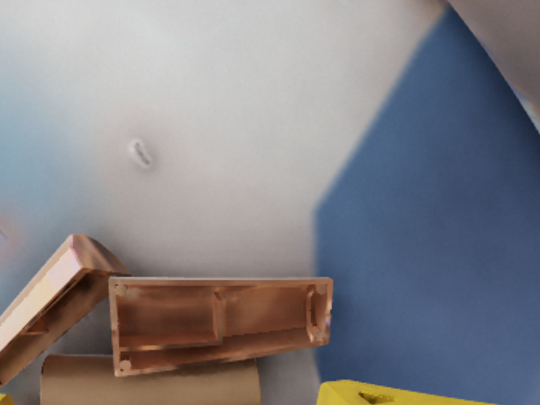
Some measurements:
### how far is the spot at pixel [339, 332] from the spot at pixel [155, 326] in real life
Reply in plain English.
Going straight from the spot at pixel [155, 326] to the spot at pixel [339, 332] covers 44 millimetres.

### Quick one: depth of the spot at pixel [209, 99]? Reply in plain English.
The distance between the camera and the spot at pixel [209, 99] comes out to 108 millimetres.

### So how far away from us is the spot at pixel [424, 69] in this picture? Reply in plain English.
Looking through the camera, the spot at pixel [424, 69] is about 117 millimetres away.

